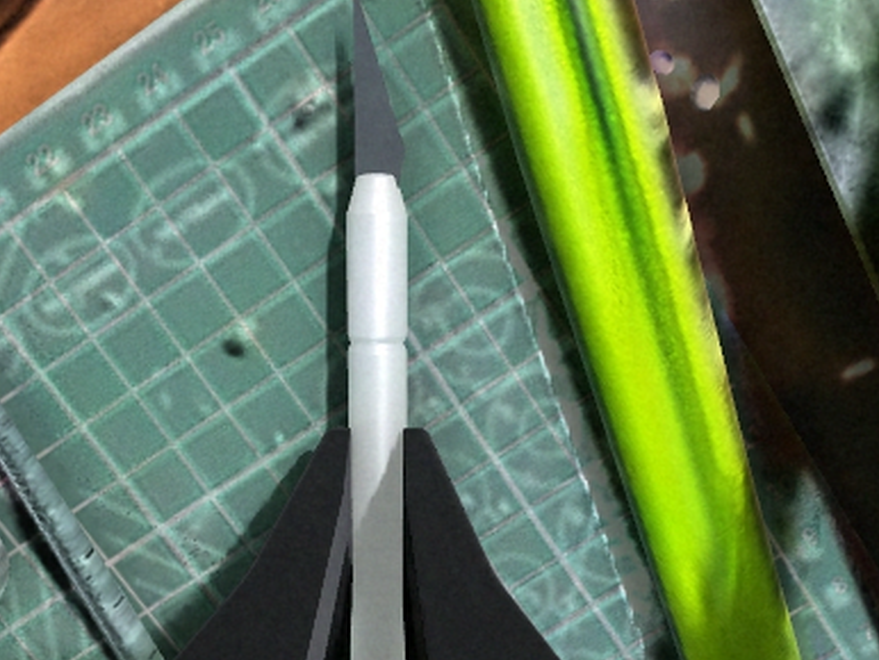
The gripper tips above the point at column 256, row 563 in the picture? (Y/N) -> Y
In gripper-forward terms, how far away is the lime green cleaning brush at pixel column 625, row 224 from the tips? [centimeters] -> 1.2 centimeters
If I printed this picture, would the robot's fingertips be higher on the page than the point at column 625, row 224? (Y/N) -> N
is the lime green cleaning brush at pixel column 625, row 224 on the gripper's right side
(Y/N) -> Y
